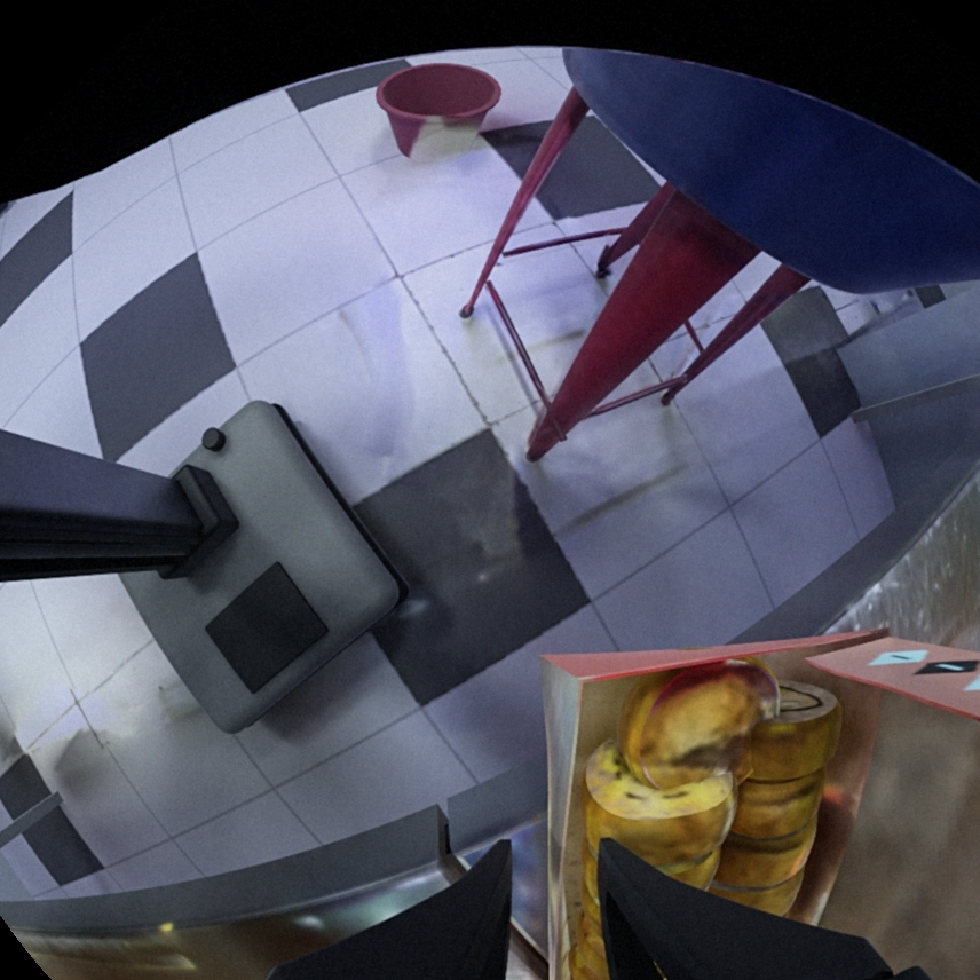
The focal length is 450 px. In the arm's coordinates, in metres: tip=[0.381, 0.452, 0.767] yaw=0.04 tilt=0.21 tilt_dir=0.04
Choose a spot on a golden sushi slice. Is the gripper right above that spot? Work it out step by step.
Golden sushi slice: pixel (787, 740)
Where the gripper would land: (453, 586)
Error right in the picture ≈ 0.067 m
Error up in the picture ≈ 0.022 m (measured parallel to the ground, though from here the point appears below the landing spot)
Picture right, in the arm's axes = (cos(yaw), sin(yaw)) = (cos(0.04), sin(0.04)) = (0.999, 0.040)
Picture up, in the arm's axes = (-sin(yaw), cos(yaw)) = (-0.040, 0.999)
Move = error right × picture right + error up × picture up = 0.067 × (0.999, 0.040) + 0.022 × (-0.040, 0.999) = (0.066, 0.025) m
Target = tip + move = (0.381, 0.452) + (0.066, 0.025) = (0.447, 0.477) m
Length of the move = √(0.066² + 0.025²) = 0.071 m
Lined up (within 0.02 m)? 0.071 ≥ 0.02, so no
